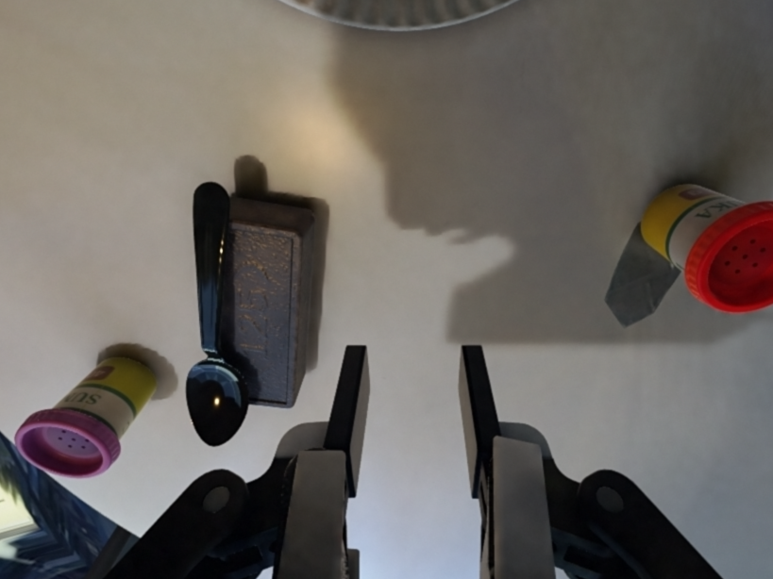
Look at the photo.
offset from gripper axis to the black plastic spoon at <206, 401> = left 12.4 cm / down 8.9 cm
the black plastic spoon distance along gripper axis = 5.9 cm
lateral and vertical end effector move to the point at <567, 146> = right 7.8 cm / up 5.3 cm
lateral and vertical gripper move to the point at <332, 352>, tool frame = left 5.5 cm / down 8.4 cm
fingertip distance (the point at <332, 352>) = 13.8 cm
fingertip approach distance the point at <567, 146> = 9.8 cm
